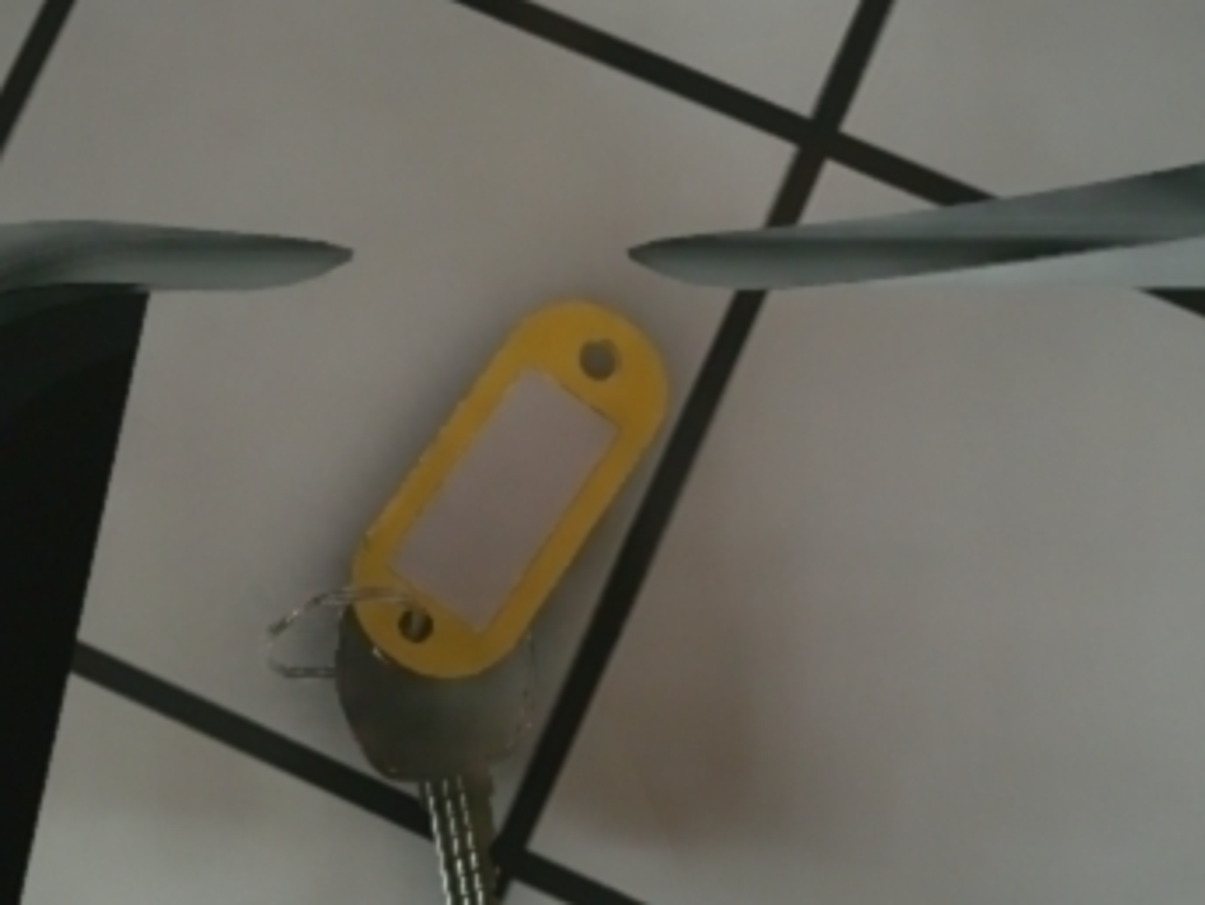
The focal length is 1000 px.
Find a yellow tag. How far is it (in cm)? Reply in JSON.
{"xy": [543, 410], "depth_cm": 12.3}
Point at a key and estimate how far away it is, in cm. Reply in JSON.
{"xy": [403, 711], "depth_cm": 12.0}
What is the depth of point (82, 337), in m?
0.017
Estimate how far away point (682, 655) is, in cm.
12.5
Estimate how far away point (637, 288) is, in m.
0.129
